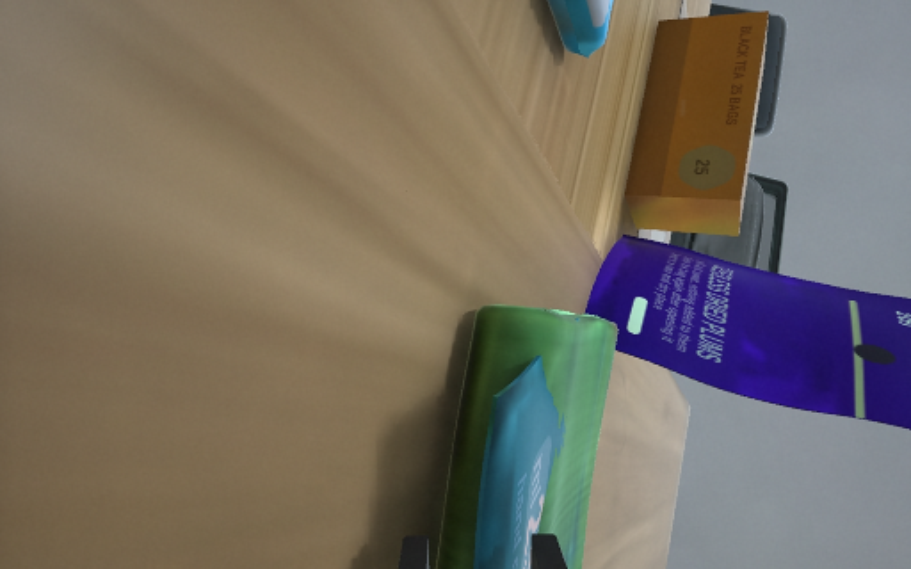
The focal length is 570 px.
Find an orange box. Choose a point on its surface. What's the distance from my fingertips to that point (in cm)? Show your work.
Where the fingertips would meet: pixel (480, 561), depth: about 16.9 cm
Orange box: pixel (691, 146), depth: about 41.2 cm
Forward = object depth - fingertip depth = 41.2 - 16.9 = 24.3 cm
Right of the fingertips: about 16.4 cm
Down from the fingertips: about -18.2 cm
Distance = sqrt(forward^2 + right^2 + down^2) = sqrt(24.3^2 + 16.4^2 + (-18.2)^2) = 34.5 cm
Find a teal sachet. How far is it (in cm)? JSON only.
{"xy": [524, 464], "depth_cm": 18.2}
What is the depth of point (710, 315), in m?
0.36
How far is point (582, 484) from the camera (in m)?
0.30
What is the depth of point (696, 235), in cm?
124.8
